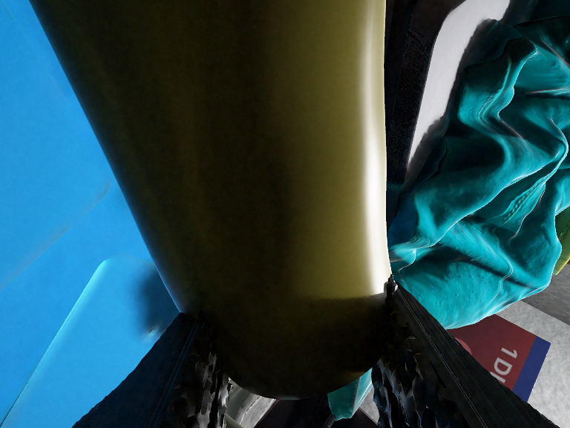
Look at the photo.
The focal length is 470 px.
Estimate the true distance between the point at column 297, row 205 and the point at column 421, row 62.
A. 4.0 inches
B. 10.6 inches
C. 17.4 inches
D. 6.5 inches
-> A.
Which has the larger distance to the camera, the point at column 297, row 205 or the point at column 421, row 62?
A. the point at column 421, row 62
B. the point at column 297, row 205
-> A.
Tell me if the point at column 48, row 300 is beyond 10 inches from the camera.
A. No
B. Yes
-> A.
The point at column 561, row 91 — depth?
A. 15.8 inches
B. 2.1 inches
C. 4.1 inches
D. 8.0 inches
-> D.
From the camera, how far is the point at column 404, row 215?
A. 15.4 inches
B. 32.7 inches
C. 3.4 inches
D. 7.3 inches
-> D.
What's the distance to the point at column 113, row 331 from the camera position?
A. 10.4 inches
B. 7.4 inches
C. 14.7 inches
D. 5.2 inches
-> B.
Find the distance between the point at column 80, row 135 and the camera.
A. 8.7 inches
B. 14.0 inches
C. 5.4 inches
-> C.
